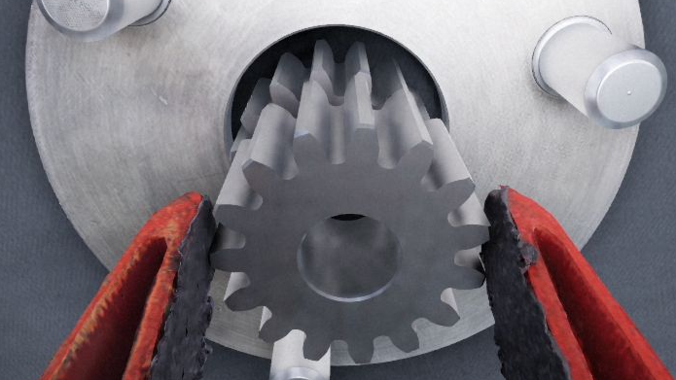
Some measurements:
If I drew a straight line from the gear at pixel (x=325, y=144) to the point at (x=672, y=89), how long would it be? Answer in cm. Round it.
about 10 centimeters
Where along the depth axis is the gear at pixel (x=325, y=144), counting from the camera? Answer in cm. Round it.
about 8 centimeters
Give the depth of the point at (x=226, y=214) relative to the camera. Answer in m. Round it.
about 0.08 meters
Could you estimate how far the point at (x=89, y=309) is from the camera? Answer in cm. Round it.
about 7 centimeters
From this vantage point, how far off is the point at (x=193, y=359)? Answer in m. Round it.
about 0.08 meters
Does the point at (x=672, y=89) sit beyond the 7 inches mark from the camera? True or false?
false
